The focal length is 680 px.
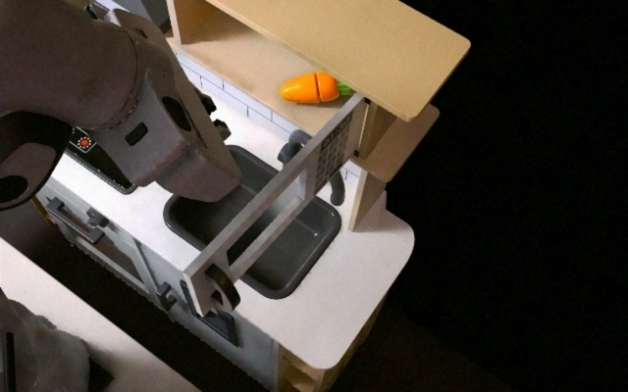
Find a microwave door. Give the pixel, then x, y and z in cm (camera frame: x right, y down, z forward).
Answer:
(256, 225), at (-5.9, 3.1, 70.3)

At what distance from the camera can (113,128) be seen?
21.53 inches

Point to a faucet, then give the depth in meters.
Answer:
(339, 186), 0.967 meters

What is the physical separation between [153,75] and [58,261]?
3.857 ft

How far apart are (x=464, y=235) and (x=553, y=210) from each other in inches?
9.61

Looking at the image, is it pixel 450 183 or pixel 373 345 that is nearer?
pixel 373 345

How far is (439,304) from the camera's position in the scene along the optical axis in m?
1.584

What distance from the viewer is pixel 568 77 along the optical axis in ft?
5.389

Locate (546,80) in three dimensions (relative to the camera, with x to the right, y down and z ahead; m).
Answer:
(0.603, -0.300, 1.779)

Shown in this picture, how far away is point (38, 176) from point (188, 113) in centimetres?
14.5

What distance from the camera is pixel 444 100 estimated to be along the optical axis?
6.032ft

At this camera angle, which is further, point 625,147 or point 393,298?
point 625,147

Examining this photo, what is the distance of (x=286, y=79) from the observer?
85.5cm

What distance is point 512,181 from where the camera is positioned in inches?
68.42

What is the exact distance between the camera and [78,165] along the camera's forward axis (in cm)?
108.3

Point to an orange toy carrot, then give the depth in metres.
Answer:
[295, 86], 0.816 metres

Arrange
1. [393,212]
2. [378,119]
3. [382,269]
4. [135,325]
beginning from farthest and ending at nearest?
[393,212] > [135,325] > [382,269] > [378,119]

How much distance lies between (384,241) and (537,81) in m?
0.970

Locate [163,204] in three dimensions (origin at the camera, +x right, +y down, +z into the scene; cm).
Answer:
(-23.3, 1.3, 106.0)

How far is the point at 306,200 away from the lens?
0.764m
